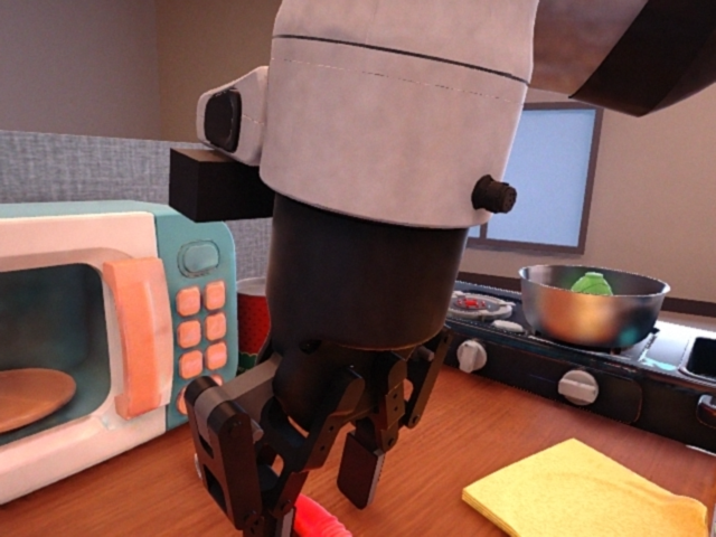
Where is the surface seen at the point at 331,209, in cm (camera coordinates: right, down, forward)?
(-0.8, -1.8, 14.1)

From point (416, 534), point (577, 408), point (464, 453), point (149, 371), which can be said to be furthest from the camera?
point (577, 408)

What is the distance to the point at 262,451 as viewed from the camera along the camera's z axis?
202mm

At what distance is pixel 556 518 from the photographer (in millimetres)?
250

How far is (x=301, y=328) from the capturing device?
165 mm

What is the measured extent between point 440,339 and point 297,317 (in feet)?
0.322

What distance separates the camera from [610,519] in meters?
0.250

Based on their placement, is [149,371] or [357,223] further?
[149,371]

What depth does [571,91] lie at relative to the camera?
0.219 metres

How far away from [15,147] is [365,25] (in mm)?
309

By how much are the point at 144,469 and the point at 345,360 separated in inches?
7.13

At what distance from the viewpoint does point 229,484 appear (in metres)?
0.165

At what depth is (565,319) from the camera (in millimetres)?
374

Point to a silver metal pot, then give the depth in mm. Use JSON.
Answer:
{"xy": [570, 308], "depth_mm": 369}

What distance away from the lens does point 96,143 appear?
362 millimetres

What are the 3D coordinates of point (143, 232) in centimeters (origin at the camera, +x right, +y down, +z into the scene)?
(-13.0, -2.2, 28.8)

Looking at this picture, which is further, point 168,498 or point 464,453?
point 464,453

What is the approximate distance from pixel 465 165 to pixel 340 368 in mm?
93
